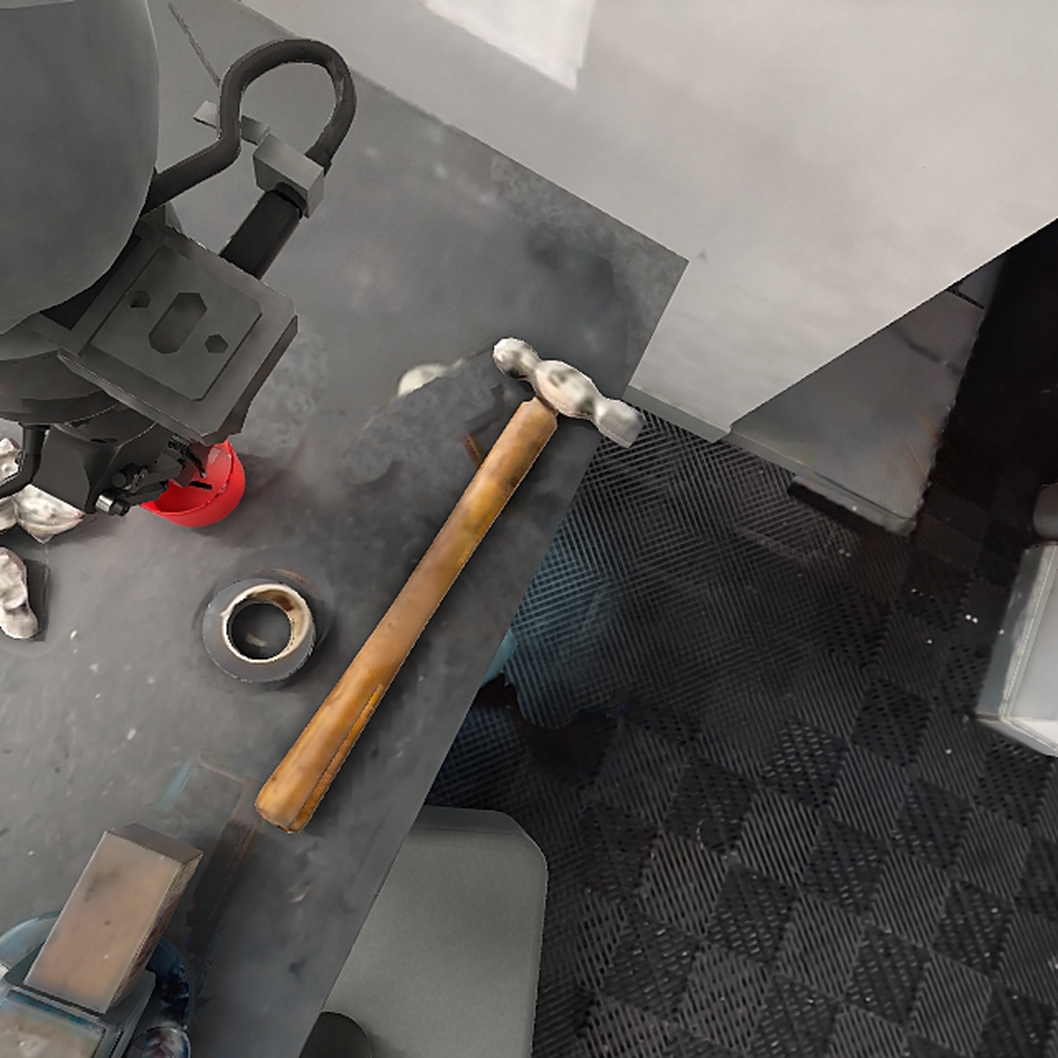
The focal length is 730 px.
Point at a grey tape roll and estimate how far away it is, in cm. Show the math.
Pixel: (301, 619)
Edges: (203, 629), (315, 629)
Size in the image = 315 − 203 = 112 px
True size ≈ 6.0 cm
Depth = focal length × true size / size in the image = 730 × 6.0 / 112 = 39.1 cm
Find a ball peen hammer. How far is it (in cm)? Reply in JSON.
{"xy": [346, 713], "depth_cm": 40.9}
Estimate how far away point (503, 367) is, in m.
0.466
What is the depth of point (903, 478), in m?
1.513
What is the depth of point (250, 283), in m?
0.183
